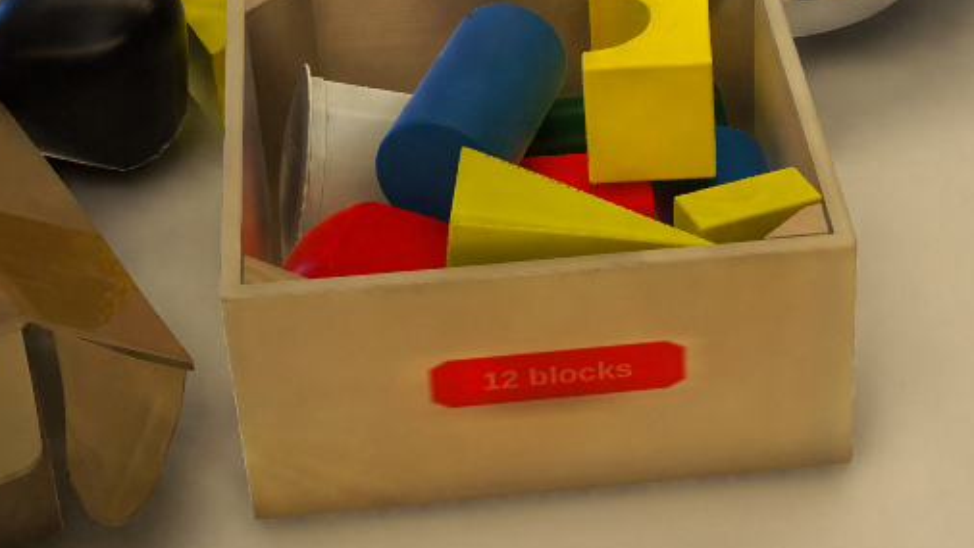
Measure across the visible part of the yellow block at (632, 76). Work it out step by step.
Actual span ≈ 2.9 cm
Edges: (583, 79), (711, 72)
Span in the image = √((711 - 583)² + (79 - 72)²) = 128 px
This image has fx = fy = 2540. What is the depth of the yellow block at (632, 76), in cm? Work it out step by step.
Distance = focal length × actual span / span in the image = 2540 × 2.9 / 128 = 57.5 cm
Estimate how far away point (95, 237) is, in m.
0.582
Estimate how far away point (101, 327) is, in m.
0.538
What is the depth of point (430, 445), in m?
0.543
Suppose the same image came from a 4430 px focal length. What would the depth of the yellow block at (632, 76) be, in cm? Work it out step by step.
Distance = focal length × actual span / span in the image = 4430 × 2.9 / 128 = 100.4 cm
